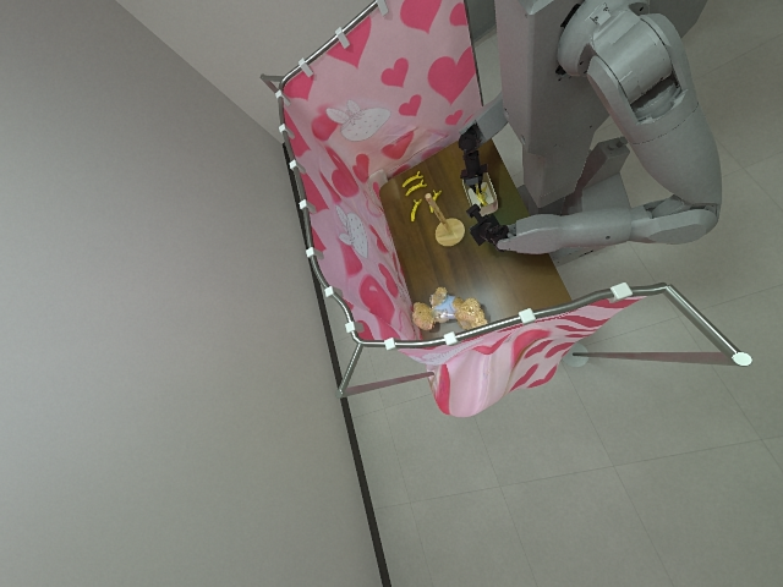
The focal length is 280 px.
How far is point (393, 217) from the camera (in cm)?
144.8
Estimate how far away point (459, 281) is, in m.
1.241
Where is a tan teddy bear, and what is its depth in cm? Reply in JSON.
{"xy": [425, 313], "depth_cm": 117.4}
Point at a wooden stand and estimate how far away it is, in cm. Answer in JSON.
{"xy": [448, 235], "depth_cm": 129.3}
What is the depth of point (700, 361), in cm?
44.6
